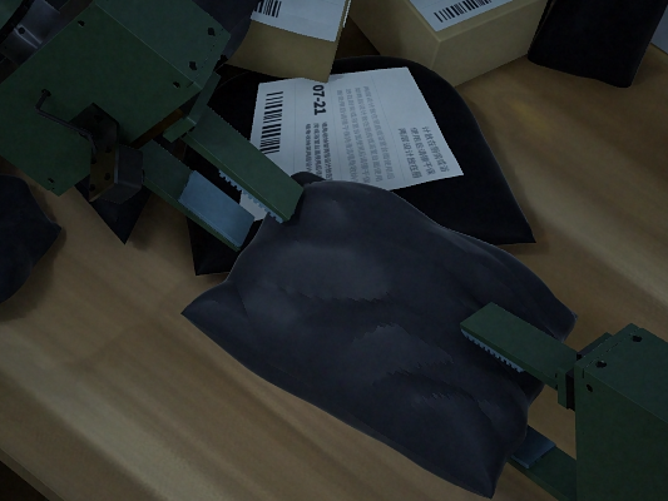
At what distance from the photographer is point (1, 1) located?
93.7 centimetres

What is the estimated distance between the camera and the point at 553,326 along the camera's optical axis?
1015 mm

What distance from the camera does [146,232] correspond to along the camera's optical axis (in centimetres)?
122.4

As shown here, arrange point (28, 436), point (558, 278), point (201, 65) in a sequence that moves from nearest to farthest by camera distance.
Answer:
1. point (201, 65)
2. point (28, 436)
3. point (558, 278)

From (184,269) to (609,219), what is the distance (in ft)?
1.02

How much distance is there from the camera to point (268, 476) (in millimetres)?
1136

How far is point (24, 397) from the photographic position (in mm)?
1138

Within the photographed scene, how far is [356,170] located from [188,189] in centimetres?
22.7

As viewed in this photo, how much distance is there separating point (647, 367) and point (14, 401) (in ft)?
1.43

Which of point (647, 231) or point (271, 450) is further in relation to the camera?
point (647, 231)

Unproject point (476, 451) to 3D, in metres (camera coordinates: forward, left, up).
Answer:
(0.952, -0.075, -0.105)

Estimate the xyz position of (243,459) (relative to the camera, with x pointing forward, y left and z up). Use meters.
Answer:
(1.140, 0.057, -0.131)

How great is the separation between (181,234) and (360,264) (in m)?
0.27

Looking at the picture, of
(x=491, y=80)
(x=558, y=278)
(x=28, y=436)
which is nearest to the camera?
(x=28, y=436)

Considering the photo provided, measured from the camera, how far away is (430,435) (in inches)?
37.64

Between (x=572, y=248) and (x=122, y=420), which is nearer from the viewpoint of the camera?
(x=122, y=420)

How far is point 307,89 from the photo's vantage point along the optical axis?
125.7 cm

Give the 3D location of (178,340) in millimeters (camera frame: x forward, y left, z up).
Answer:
(1181, 101, -58)

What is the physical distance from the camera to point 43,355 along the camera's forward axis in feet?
3.80

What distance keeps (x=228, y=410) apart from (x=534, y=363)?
28.0 cm

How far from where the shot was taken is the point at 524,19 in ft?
4.35

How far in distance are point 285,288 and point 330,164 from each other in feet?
0.81

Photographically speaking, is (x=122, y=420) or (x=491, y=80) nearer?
(x=122, y=420)
